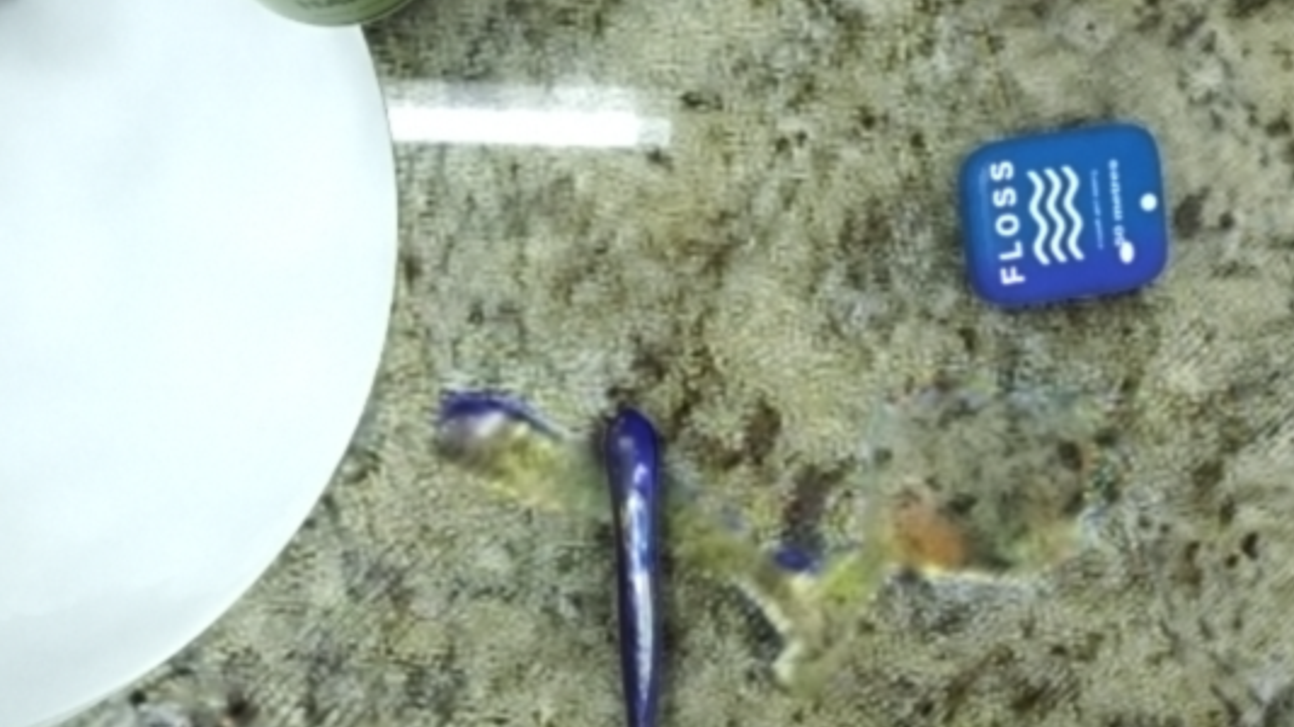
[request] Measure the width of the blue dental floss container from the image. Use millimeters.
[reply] 53
